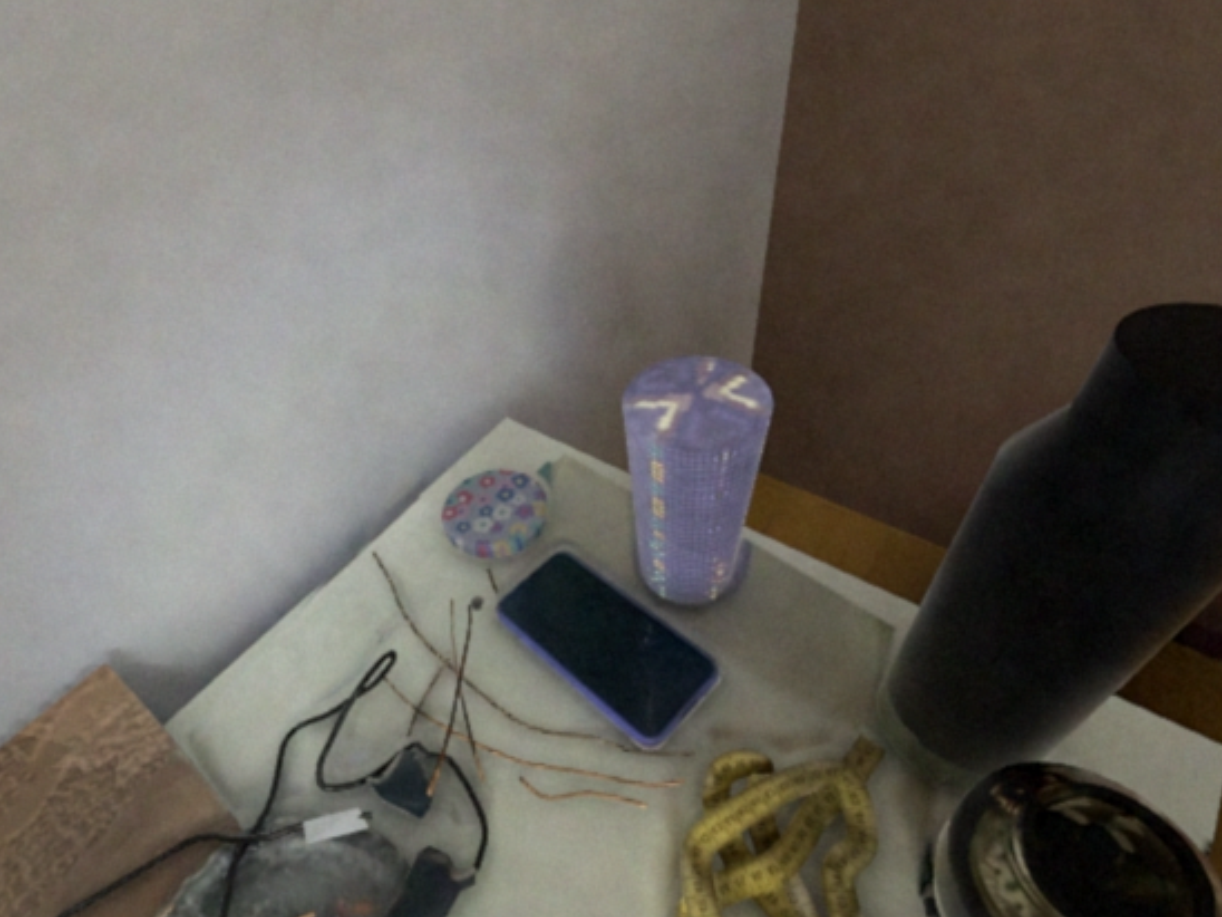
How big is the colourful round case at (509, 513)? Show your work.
True span ≈ 9.3 cm
Opposite edges: (442, 513), (548, 513)
Span in pixels = 548 − 442 = 106 px
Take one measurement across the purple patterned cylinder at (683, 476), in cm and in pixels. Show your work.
True span ≈ 8.0 cm
Opposite edges: (628, 462), (751, 493)
Span in pixels = √((751 − 628)² + (493 − 462)²) = 127 px
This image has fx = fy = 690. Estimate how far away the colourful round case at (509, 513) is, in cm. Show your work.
Distance = focal length × true span / span in pixels = 690 × 9.3 / 106 = 60.5 cm
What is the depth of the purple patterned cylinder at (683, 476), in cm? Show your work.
Distance = focal length × true span / span in pixels = 690 × 8.0 / 127 = 43.5 cm
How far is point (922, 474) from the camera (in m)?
1.236
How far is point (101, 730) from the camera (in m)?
0.482
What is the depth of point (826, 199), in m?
1.044
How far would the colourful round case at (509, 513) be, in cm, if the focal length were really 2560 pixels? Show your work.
Distance = focal length × true span / span in pixels = 2560 × 9.3 / 106 = 224.6 cm
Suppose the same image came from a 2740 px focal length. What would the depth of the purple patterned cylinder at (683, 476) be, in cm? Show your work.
Distance = focal length × true span / span in pixels = 2740 × 8.0 / 127 = 172.6 cm
